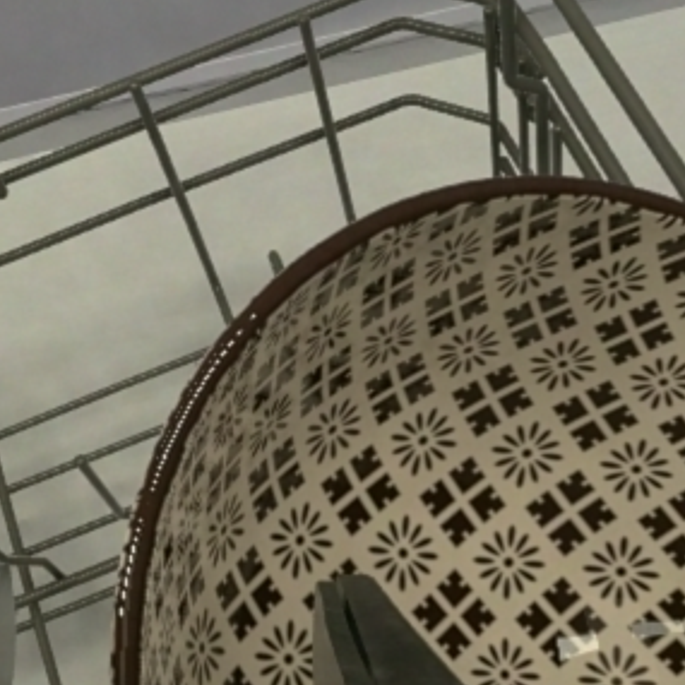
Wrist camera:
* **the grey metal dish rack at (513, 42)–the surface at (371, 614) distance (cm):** 29.8
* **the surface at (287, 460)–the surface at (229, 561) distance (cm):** 1.6
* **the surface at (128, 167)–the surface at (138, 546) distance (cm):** 53.4
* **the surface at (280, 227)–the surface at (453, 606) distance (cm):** 43.3
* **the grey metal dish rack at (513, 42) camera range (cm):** 39.9
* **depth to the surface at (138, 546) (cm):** 13.6
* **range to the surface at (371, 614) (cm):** 12.7
